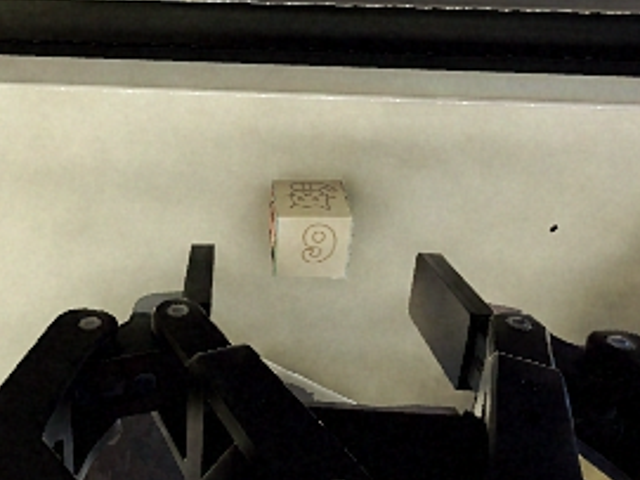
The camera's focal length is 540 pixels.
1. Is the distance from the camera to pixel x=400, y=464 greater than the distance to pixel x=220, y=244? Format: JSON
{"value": false}
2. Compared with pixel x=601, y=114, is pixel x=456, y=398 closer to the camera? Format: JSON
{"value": false}
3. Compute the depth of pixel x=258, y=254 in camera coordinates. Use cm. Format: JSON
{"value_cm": 25.0}
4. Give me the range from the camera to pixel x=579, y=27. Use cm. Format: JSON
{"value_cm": 27.1}
